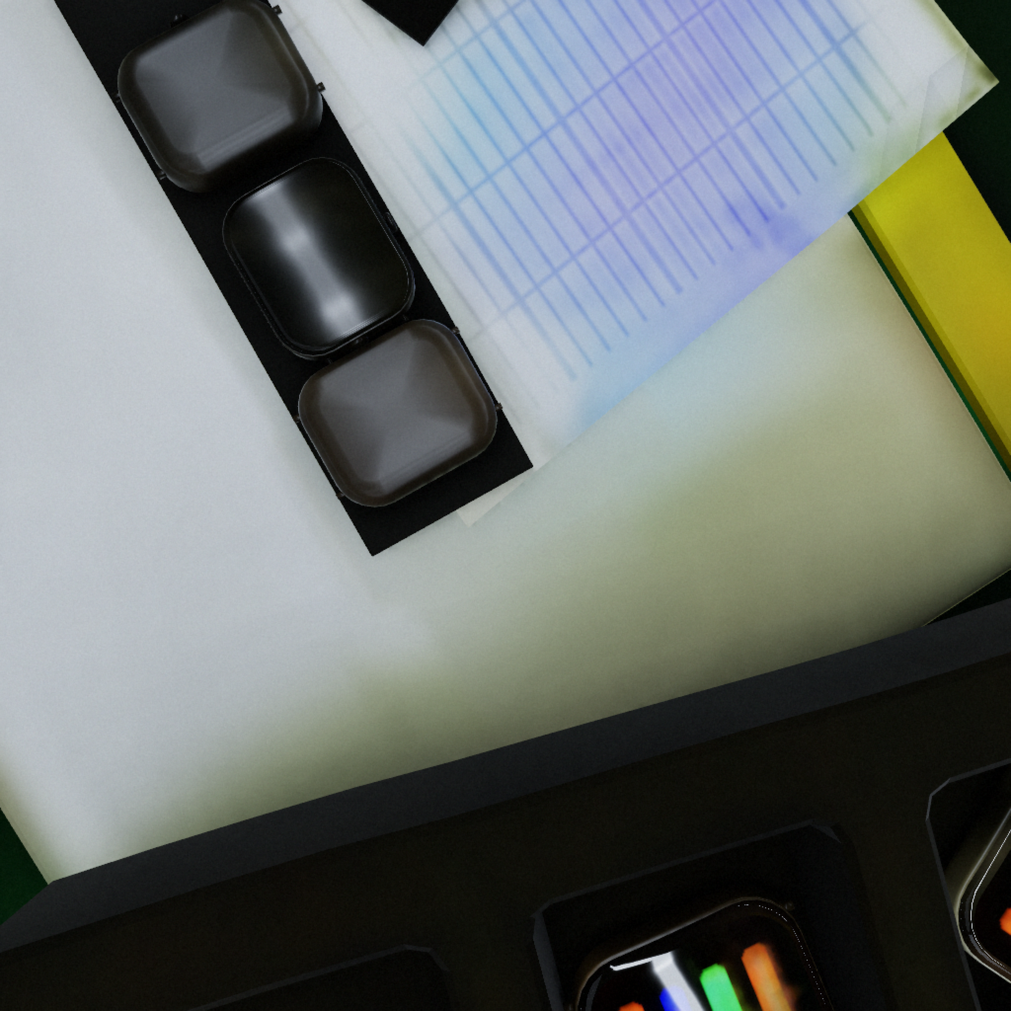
What is the direct line distance between the watch at (374, 437) and the dark watch at (356, 284)? Give it in centimetres.
4.1 centimetres
narrower than 10 centimetres, the watch at (374, 437)?
yes
I want to know how far the dark watch at (356, 284) is from the camera. Give it in centimetres.
22.1 centimetres
